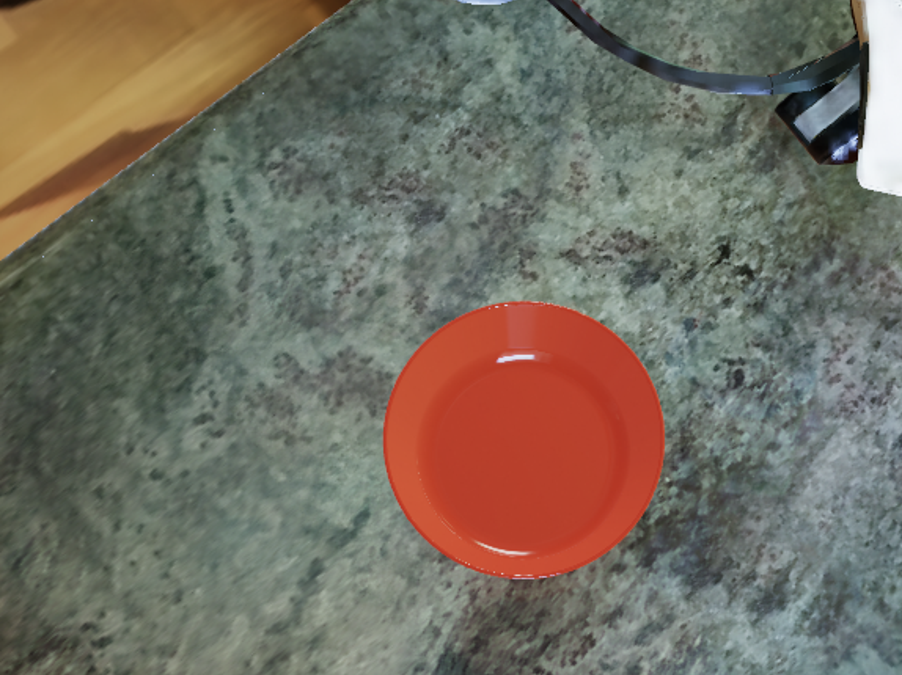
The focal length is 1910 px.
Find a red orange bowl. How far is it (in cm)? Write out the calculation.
Location: (520, 487)
Edge pixels: (383, 440), (664, 440)
Apparent size = 664 − 383 = 281 px
Actual size ≈ 12.0 cm
Depth = focal length × actual size ÷ apparent size = 1910 × 12.0 ÷ 281 = 81.6 cm
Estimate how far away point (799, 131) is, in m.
0.69
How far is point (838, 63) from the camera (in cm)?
60.9
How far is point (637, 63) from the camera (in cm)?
60.2
